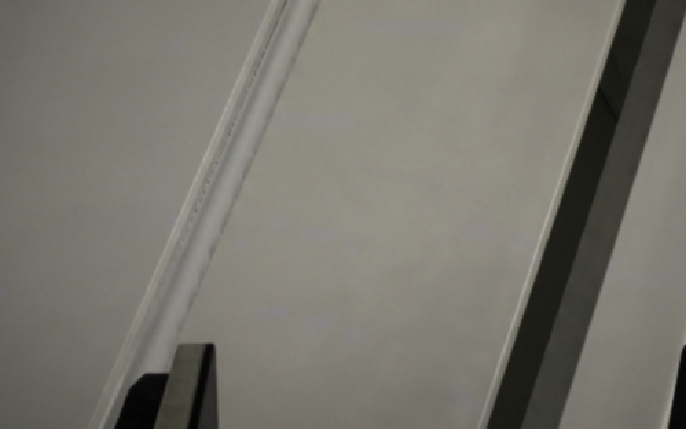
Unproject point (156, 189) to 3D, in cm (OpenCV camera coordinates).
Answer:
(-9.9, -1.4, 44.4)

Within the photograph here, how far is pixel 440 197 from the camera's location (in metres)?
0.345

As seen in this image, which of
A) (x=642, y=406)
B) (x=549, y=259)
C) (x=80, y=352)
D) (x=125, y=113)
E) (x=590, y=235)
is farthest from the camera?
(x=549, y=259)

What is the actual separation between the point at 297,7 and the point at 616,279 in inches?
10.55

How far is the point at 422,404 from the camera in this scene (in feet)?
1.022

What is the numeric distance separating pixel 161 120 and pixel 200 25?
0.062 metres

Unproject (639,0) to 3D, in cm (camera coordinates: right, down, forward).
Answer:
(20.3, -14.6, 57.3)

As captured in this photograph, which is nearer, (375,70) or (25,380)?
(375,70)

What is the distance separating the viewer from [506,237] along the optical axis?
321mm

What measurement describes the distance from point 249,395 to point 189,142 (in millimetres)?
152

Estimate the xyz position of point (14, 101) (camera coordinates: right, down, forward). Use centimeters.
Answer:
(-22.0, -7.6, 55.8)

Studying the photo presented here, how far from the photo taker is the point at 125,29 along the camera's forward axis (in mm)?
521

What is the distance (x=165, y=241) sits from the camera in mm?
423

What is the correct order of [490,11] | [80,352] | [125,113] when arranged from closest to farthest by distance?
[490,11], [80,352], [125,113]

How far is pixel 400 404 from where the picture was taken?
31.6 cm

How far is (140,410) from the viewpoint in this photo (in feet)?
0.424

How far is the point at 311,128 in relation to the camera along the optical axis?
40.0 centimetres

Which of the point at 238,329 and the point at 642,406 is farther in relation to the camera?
the point at 238,329

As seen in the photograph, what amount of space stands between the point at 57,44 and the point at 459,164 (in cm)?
33.3

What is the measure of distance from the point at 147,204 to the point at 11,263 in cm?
10.5

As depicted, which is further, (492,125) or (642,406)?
(492,125)

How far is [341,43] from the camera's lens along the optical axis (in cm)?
41.3

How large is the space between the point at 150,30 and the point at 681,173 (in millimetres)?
332
